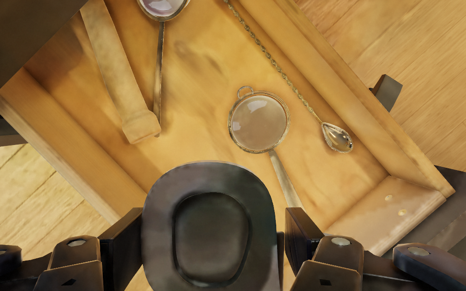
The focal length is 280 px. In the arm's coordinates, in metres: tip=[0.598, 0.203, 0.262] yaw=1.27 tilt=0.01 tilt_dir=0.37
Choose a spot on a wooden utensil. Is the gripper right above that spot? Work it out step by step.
Wooden utensil: at (97, 19)
Spot straight below the gripper: (225, 158)
Offset right in the image ≈ -0.137 m
Offset up in the image ≈ 0.156 m
Image right, in the arm's axes = (cos(yaw), sin(yaw)) = (cos(1.27), sin(1.27)) = (0.296, 0.955)
Image up, in the arm's axes = (-sin(yaw), cos(yaw)) = (-0.955, 0.296)
Move = offset right · image right + offset up · image up = -0.137 · (0.296, 0.955) + 0.156 · (-0.955, 0.296) = (-0.190, -0.085) m
New position = tip + move = (0.598, 0.203) + (-0.190, -0.085) = (0.408, 0.118) m
Distance to move = √((-0.190)² + (-0.085)²) = 0.208 m
Lined up (within 0.02 m)? 0.208 ≥ 0.02, so no
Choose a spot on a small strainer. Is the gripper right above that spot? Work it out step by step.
Small strainer: at (260, 113)
Spot straight below the gripper: (225, 158)
Offset right in the image ≈ 0.040 m
Offset up in the image ≈ 0.056 m
Image right, in the arm's axes = (cos(yaw), sin(yaw)) = (cos(1.27), sin(1.27)) = (0.296, 0.955)
Image up, in the arm's axes = (-sin(yaw), cos(yaw)) = (-0.955, 0.296)
Move = offset right · image right + offset up · image up = 0.040 · (0.296, 0.955) + 0.056 · (-0.955, 0.296) = (-0.042, 0.055) m
New position = tip + move = (0.598, 0.203) + (-0.042, 0.055) = (0.556, 0.258) m
Distance to move = √((-0.042)² + 0.055²) = 0.069 m
Lined up (within 0.02 m)? 0.069 ≥ 0.02, so no
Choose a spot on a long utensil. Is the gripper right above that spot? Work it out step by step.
Long utensil: at (346, 145)
Spot straight below the gripper: (225, 158)
Offset right in the image ≈ 0.147 m
Offset up in the image ≈ 0.018 m
Image right, in the arm's axes = (cos(yaw), sin(yaw)) = (cos(1.27), sin(1.27)) = (0.296, 0.955)
Image up, in the arm's axes = (-sin(yaw), cos(yaw)) = (-0.955, 0.296)
Move = offset right · image right + offset up · image up = 0.147 · (0.296, 0.955) + 0.018 · (-0.955, 0.296) = (0.026, 0.146) m
New position = tip + move = (0.598, 0.203) + (0.026, 0.146) = (0.624, 0.349) m
Distance to move = √(0.026² + 0.146²) = 0.148 m
Lined up (within 0.02 m)? 0.148 ≥ 0.02, so no
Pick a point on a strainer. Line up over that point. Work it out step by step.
Strainer: at (160, 5)
Spot straight below the gripper: (225, 158)
Offset right in the image ≈ -0.076 m
Offset up in the image ≈ 0.181 m
Image right, in the arm's axes = (cos(yaw), sin(yaw)) = (cos(1.27), sin(1.27)) = (0.296, 0.955)
Image up, in the arm's axes = (-sin(yaw), cos(yaw)) = (-0.955, 0.296)
Move = offset right · image right + offset up · image up = -0.076 · (0.296, 0.955) + 0.181 · (-0.955, 0.296) = (-0.195, -0.019) m
New position = tip + move = (0.598, 0.203) + (-0.195, -0.019) = (0.403, 0.184) m
Distance to move = √((-0.195)² + (-0.019)²) = 0.196 m
Lined up before moving (within 0.02 m)? 0.196 ≥ 0.02, so no
